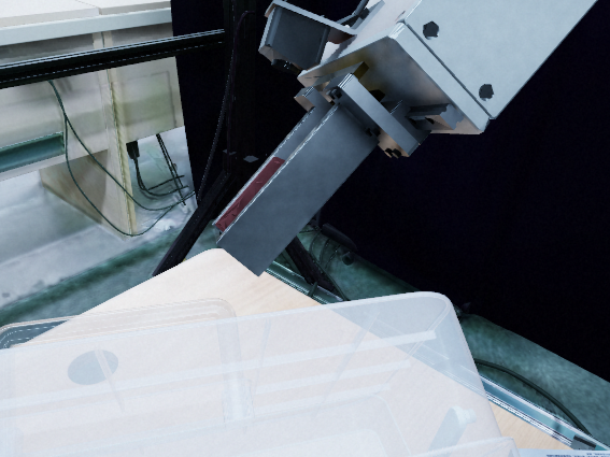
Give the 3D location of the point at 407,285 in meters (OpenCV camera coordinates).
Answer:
(0.325, 0.181, 1.728)

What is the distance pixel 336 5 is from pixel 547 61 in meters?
0.686

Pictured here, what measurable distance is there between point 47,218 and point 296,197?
196.3 cm

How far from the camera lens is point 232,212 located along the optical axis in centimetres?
25.6

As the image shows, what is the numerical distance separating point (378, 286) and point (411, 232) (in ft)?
0.741

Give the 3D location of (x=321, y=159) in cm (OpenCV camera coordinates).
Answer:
(0.6, -2.7, 21.7)

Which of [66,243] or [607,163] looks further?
[66,243]

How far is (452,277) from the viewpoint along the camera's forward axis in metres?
1.532

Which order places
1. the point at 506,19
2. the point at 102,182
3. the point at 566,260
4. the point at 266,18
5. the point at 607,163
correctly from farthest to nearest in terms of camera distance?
the point at 102,182
the point at 266,18
the point at 566,260
the point at 607,163
the point at 506,19

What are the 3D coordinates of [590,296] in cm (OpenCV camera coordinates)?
(72.5, 17.2, 136.7)

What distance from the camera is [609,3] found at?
115.8 cm

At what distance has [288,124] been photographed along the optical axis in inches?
76.10

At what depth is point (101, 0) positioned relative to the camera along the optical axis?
1.585 metres

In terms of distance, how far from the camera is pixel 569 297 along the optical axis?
55.35 inches

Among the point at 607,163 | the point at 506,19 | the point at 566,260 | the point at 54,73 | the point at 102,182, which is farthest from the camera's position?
the point at 102,182

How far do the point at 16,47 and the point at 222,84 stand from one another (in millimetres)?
535

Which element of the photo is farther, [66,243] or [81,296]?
[66,243]

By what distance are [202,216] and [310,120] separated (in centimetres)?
138.5

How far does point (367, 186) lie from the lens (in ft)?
5.547

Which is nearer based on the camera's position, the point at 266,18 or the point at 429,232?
the point at 429,232

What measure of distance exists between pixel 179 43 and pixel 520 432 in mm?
1160

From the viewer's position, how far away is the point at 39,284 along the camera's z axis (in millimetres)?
1656

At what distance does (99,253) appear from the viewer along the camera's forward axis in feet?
5.917
